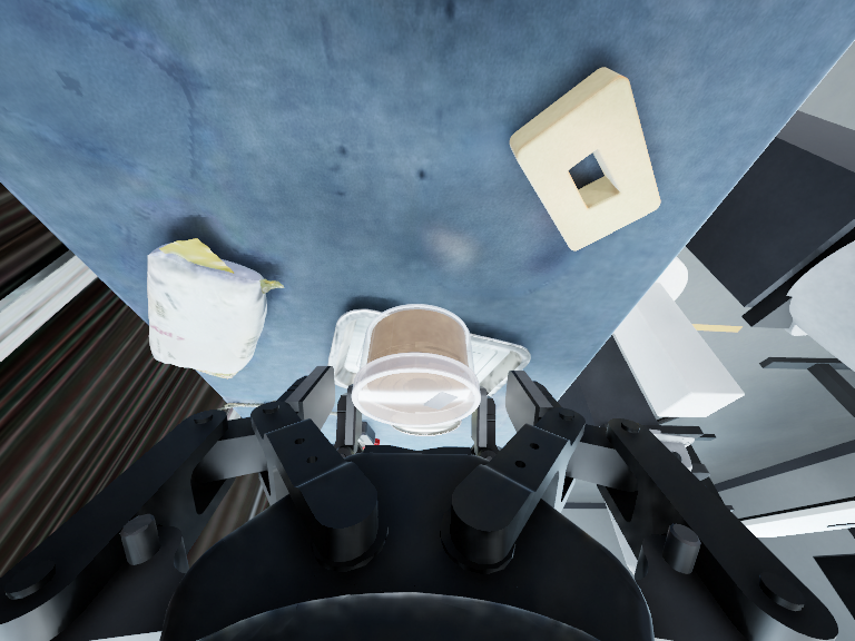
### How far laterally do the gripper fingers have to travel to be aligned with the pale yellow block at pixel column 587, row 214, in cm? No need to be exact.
right 12 centimetres

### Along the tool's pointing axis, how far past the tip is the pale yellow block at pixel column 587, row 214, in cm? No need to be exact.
10 centimetres

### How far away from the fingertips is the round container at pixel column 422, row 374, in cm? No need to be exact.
1 centimetre

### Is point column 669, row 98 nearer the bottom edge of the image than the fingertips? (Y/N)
N

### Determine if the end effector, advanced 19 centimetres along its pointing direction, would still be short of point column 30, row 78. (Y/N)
N

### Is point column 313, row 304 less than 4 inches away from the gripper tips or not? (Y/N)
N

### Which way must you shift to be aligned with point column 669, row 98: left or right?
right

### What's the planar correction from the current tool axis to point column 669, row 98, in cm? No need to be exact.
right 16 centimetres, up 16 centimetres

